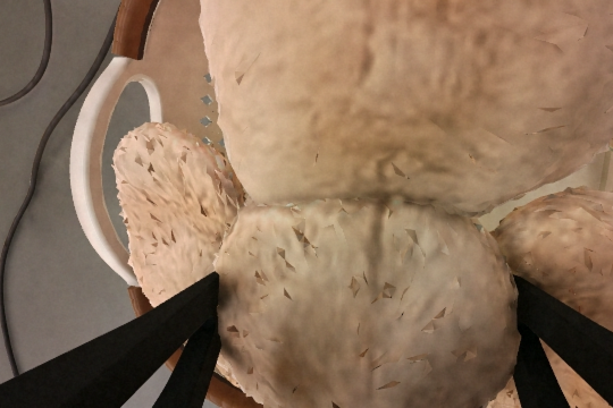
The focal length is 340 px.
Prompt: The dark grey cable seen at (97,62), left or right of the fingertips, and how much?
Response: Left by 24.7 centimetres

Prompt: would 50 centimetres of forward travel leave the gripper short of the dark grey cable seen at (97,62)
Reply YES or NO.
Response: NO

Prompt: vertical offset of the dark grey cable seen at (97,62) from the tool axis in the end effector's frame?
Response: Up by 3.1 centimetres

